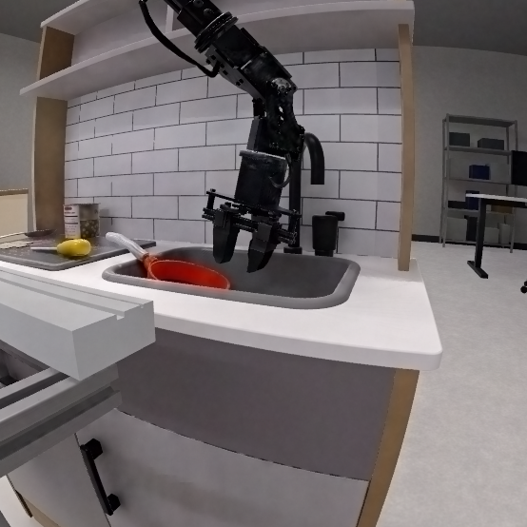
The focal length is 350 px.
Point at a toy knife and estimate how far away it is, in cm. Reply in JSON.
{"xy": [75, 250], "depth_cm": 36.2}
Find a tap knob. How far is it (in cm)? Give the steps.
Position in the image: (321, 233)
Opposite edges: (328, 211), (328, 250)
Apparent size = 250 - 211 = 39 px
Real size ≈ 4.8 cm
Depth = focal length · real size / apparent size = 350 · 4.8 / 39 = 43.1 cm
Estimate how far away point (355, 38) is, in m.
0.364
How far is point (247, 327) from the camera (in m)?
0.210
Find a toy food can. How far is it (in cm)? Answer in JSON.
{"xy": [87, 225], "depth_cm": 52.7}
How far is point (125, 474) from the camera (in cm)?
29.4
